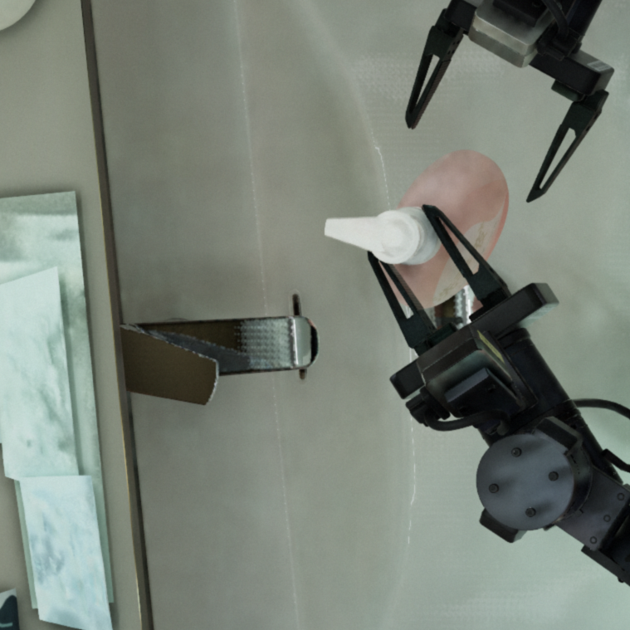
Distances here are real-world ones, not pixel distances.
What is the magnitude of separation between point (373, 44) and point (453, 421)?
477mm

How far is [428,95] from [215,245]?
0.244 meters

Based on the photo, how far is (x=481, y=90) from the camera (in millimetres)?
2221

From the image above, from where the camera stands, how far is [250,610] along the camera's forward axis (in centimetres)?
216.8

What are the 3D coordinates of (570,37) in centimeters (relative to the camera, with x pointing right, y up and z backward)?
(15.3, 16.5, -188.0)

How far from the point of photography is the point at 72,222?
6.289 ft

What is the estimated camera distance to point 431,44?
1.983 metres

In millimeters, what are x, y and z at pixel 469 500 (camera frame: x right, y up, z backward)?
(109, -131, -2234)

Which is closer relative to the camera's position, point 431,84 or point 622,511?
point 622,511

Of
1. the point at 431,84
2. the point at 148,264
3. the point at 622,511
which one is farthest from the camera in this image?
the point at 148,264

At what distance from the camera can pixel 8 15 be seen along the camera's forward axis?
1.899 meters

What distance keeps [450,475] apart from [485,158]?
310mm

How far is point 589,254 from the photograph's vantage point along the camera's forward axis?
2216 millimetres

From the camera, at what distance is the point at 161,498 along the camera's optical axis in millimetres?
2182

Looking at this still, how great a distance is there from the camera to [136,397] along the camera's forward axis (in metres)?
2.186

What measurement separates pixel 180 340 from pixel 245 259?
0.425 feet

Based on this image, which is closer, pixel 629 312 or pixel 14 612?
pixel 14 612
